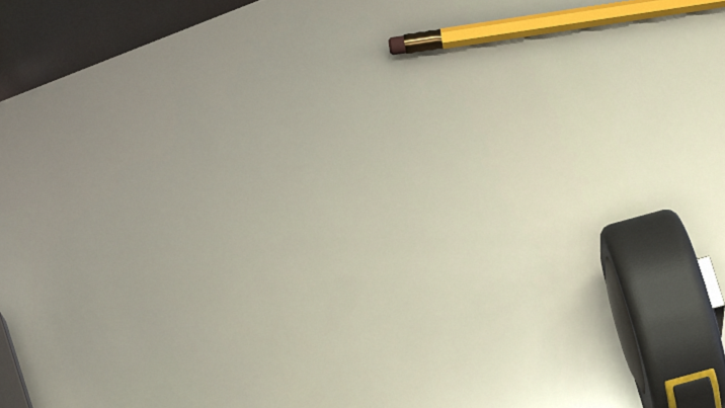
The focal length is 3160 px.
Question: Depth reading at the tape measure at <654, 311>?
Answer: 108.3 centimetres.

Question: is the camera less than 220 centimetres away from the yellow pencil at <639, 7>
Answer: Yes.

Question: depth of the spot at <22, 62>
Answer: 120.6 centimetres.

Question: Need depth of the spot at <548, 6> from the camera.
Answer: 119.4 centimetres.

